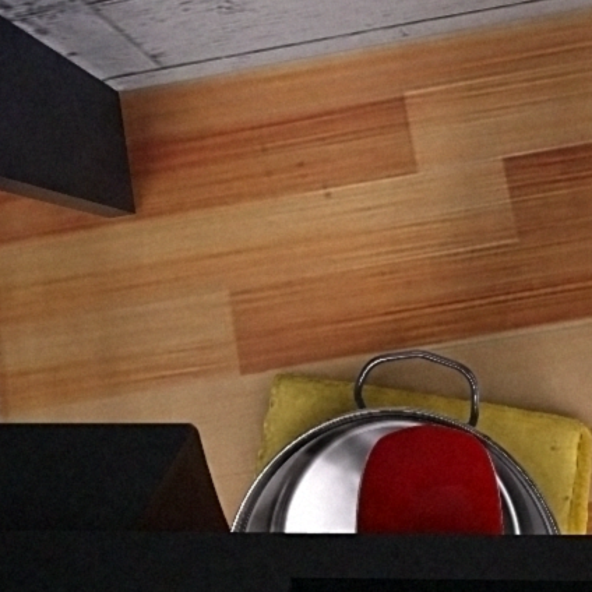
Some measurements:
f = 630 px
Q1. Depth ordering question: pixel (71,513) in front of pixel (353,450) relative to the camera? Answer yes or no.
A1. yes

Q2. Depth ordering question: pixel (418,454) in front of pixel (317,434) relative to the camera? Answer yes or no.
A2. yes

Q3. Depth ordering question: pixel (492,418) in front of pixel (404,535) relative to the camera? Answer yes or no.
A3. no

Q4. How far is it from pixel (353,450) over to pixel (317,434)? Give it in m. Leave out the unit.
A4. 0.030

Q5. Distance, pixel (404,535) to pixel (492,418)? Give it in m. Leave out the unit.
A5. 0.185

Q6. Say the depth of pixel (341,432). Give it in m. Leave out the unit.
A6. 0.219

